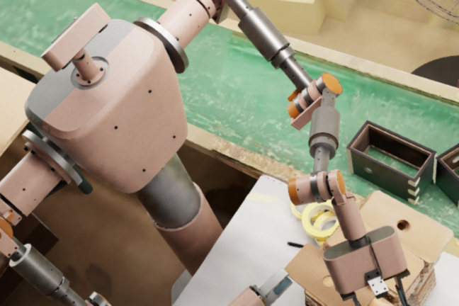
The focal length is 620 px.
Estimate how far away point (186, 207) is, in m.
1.76
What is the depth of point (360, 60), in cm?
204.2
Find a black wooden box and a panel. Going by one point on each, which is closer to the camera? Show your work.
Black wooden box: pixel (423, 177), depth ~ 167.3 cm
Panel: pixel (432, 236), depth ~ 134.1 cm
Compare the depths: 134.1 < 167.3
Closer to the camera: panel
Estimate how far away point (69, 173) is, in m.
1.34
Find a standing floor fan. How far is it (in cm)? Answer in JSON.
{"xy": [448, 12], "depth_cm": 193.4}
